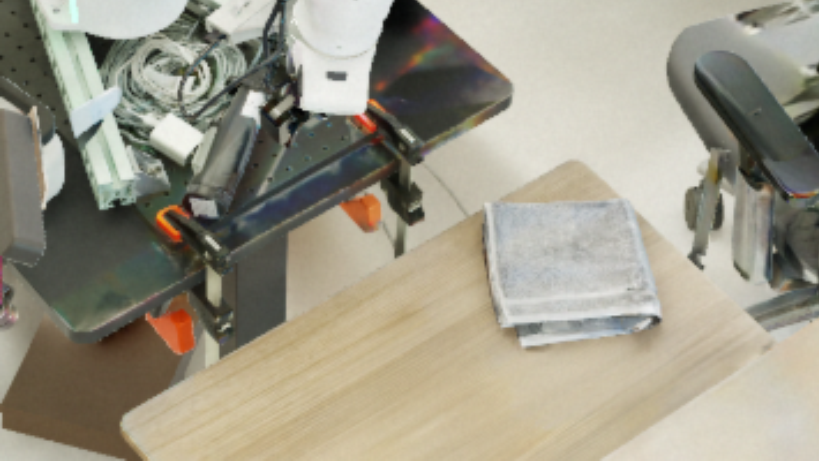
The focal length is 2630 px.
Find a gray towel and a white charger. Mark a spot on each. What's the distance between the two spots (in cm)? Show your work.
Gray towel: pixel (575, 289), depth ≈ 283.4 cm
White charger: pixel (178, 146), depth ≈ 283.4 cm
Gap across the image ≈ 45.5 cm
Depth gap = 283.4 - 283.4 = 0.0 cm
Distance = √(gap across the image² + depth gap²) = √(45.5² + 0.0²) = 45.5 cm
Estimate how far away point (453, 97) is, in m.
2.979
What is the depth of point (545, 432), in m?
2.727
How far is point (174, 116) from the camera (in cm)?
285.5
